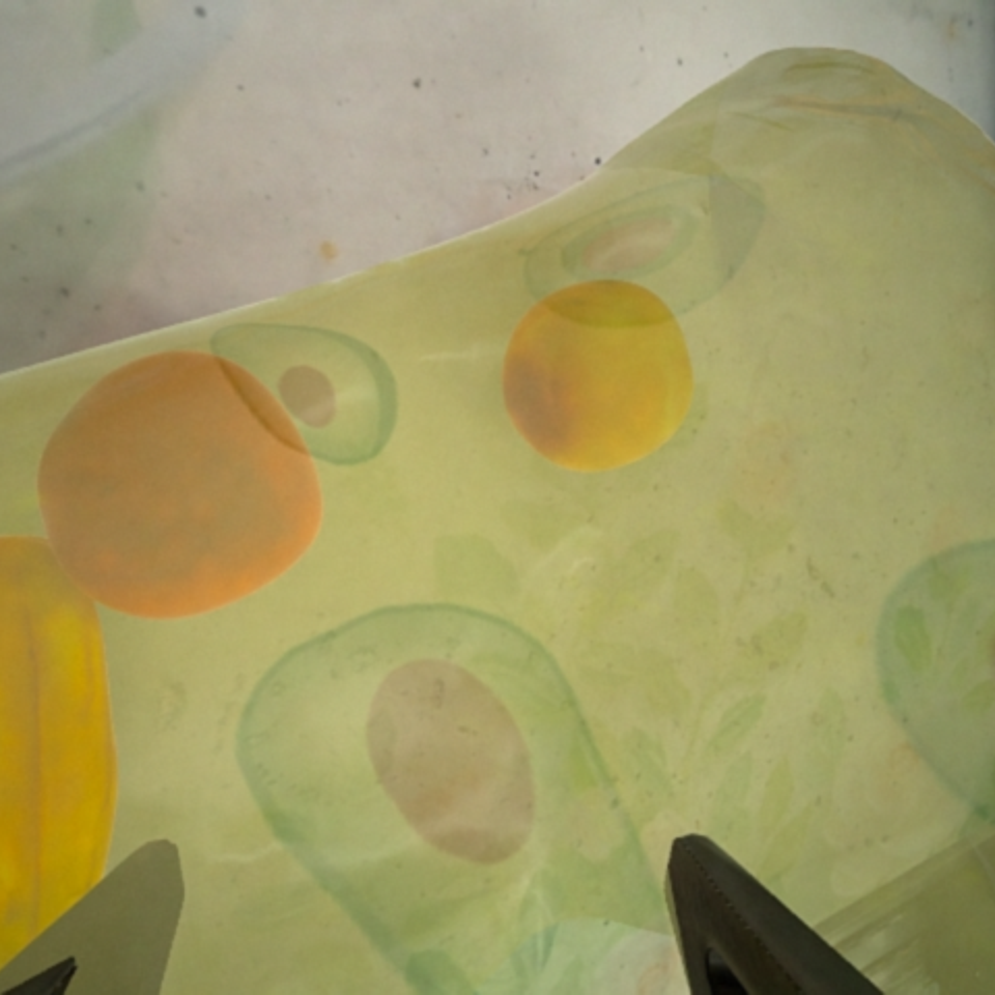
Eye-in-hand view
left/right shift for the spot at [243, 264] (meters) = 0.062 to the left
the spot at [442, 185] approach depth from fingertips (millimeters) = 172
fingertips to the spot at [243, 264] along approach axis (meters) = 0.140
